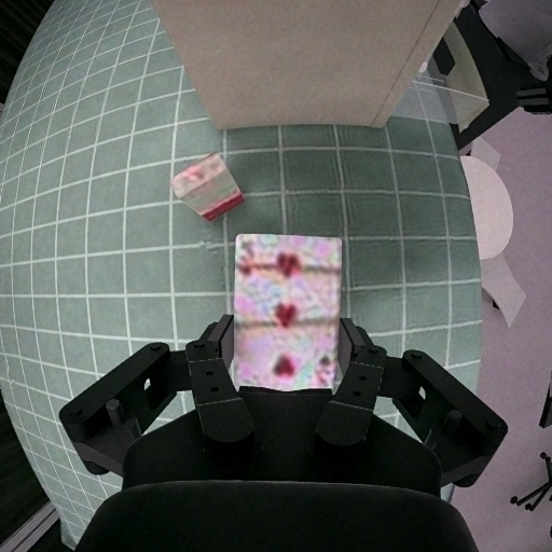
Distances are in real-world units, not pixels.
**Question:** Give me the direct distance from pixel <413, 8> to pixel <262, 88>.
**Answer:** 4.4 inches

**Question:** Give me the direct distance from pixel <111, 390> to pixel <423, 45>.
**Answer:** 8.6 inches

**Question:** Give me the direct distance from pixel <318, 535> to pixel <274, 417>.
**Answer:** 2.2 inches

**Question:** Depth to pixel <318, 535>, please.
**Answer:** 0.7 inches

